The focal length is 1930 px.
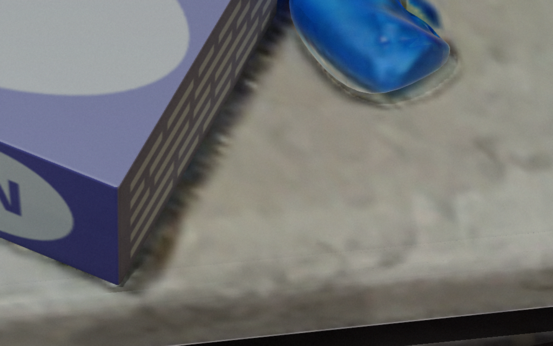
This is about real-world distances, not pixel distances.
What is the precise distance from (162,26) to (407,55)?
84mm

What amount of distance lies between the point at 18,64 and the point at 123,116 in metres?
0.038

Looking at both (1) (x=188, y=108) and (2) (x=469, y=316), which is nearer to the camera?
(1) (x=188, y=108)

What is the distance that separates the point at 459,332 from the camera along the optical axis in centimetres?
71.0

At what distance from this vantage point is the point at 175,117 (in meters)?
0.594

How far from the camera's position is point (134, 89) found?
58.4 centimetres

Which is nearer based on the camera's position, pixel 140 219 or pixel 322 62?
pixel 140 219

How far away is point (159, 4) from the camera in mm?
604

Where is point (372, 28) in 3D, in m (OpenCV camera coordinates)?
(0.031, -0.047, 0.627)

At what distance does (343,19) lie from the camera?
0.638 metres

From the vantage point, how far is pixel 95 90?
583 mm

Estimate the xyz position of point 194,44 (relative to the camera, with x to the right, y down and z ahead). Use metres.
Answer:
(-0.025, -0.040, 0.596)

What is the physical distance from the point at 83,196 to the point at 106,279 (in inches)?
1.66

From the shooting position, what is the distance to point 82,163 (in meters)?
0.567

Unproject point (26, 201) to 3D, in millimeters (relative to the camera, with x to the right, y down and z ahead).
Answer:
(-76, 9, 590)

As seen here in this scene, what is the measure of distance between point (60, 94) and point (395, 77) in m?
0.117

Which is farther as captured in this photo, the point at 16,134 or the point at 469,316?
the point at 469,316

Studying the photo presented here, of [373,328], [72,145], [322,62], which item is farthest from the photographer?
[373,328]

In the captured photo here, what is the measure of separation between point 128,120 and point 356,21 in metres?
0.096

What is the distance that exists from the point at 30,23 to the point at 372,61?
0.112m

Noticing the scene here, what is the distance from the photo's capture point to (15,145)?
569mm

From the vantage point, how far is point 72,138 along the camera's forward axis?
0.572 meters

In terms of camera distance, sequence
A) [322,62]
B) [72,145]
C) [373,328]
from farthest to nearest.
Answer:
[373,328]
[322,62]
[72,145]
